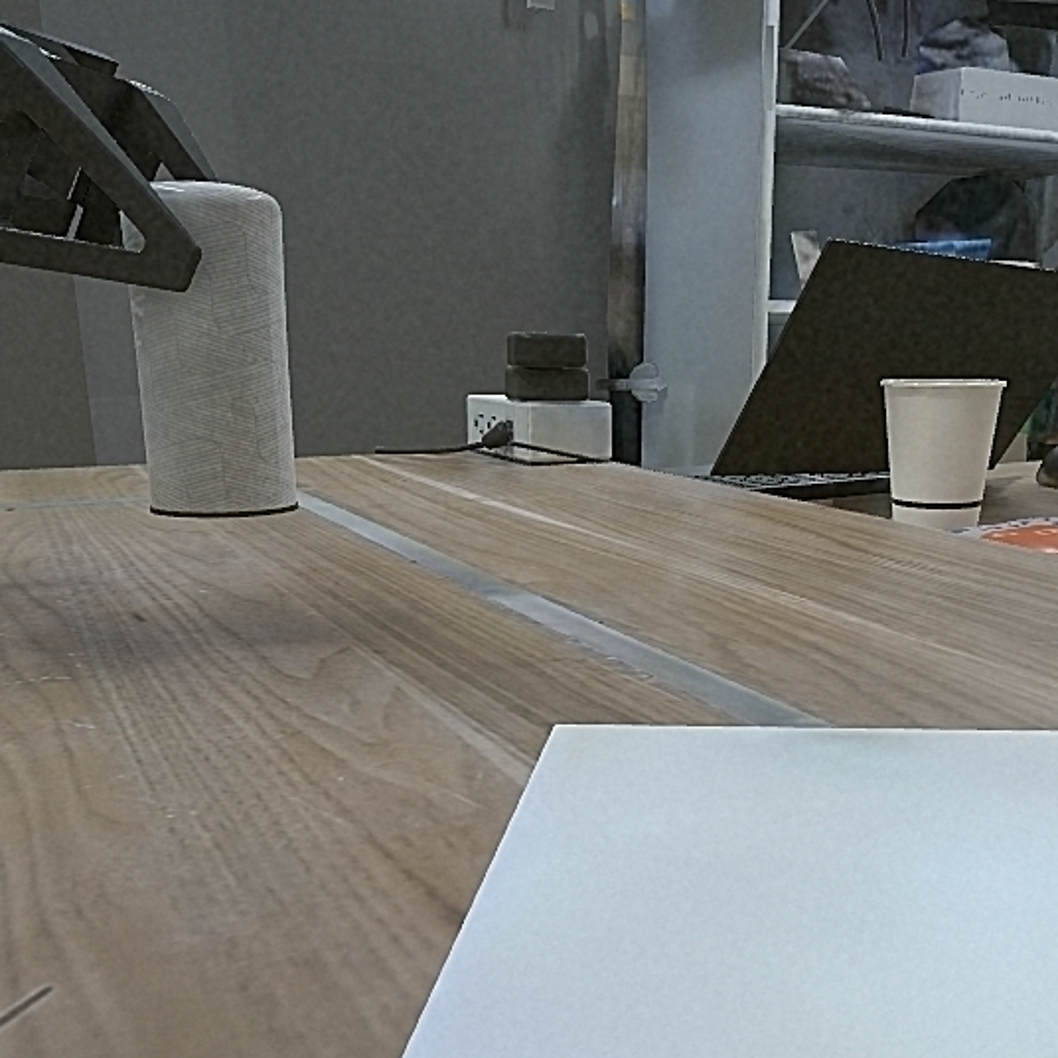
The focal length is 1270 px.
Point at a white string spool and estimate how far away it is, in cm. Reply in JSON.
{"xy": [226, 421], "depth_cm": 40.4}
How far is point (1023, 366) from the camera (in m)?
1.075
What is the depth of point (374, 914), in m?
0.233
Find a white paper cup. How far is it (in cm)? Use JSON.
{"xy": [936, 470], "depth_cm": 89.1}
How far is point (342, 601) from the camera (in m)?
0.499
